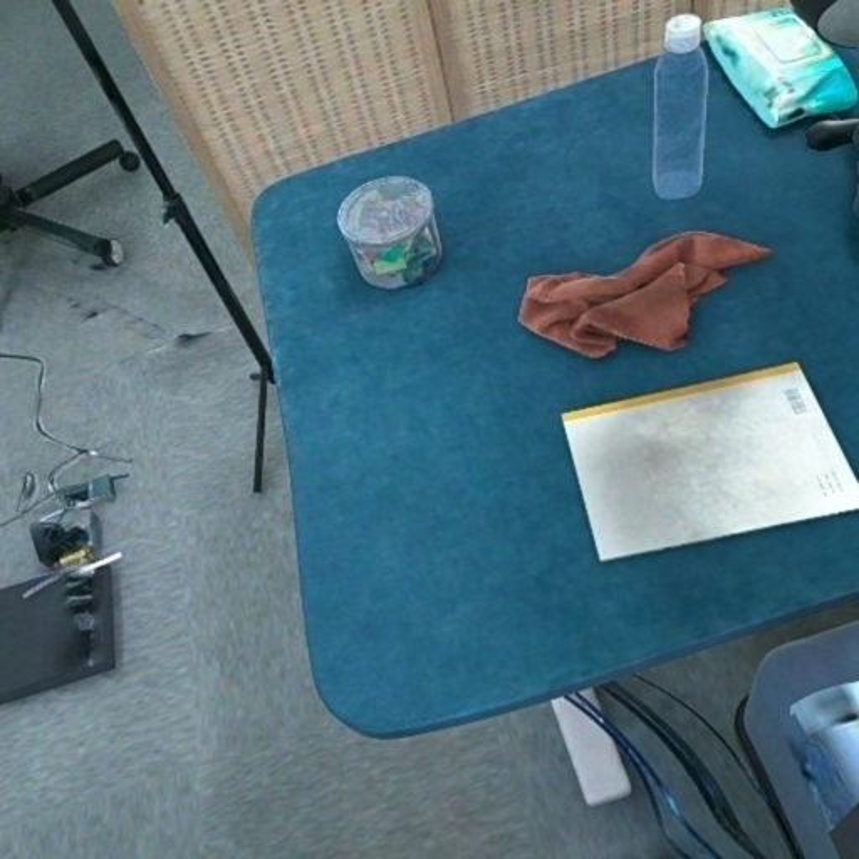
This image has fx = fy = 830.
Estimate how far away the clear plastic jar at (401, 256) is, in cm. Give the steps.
Actual size: about 9.2 cm
Edge pixels: (359, 270), (441, 244)
Apparent size = sqrt((441 - 359)^2 + (270 - 244)^2) = 86 px
Depth = focal length * actual size / apparent size = 830 * 9.2 / 86 = 88.8 cm
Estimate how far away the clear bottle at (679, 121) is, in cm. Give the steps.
Actual size: about 4.8 cm
Edge pixels: (654, 121), (704, 122)
Apparent size = sqrt((704 - 654)^2 + (122 - 121)^2) = 50 px
Depth = focal length * actual size / apparent size = 830 * 4.8 / 50 = 79.7 cm
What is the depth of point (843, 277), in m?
0.784
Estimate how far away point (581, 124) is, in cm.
99.5
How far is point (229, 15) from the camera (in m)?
1.312
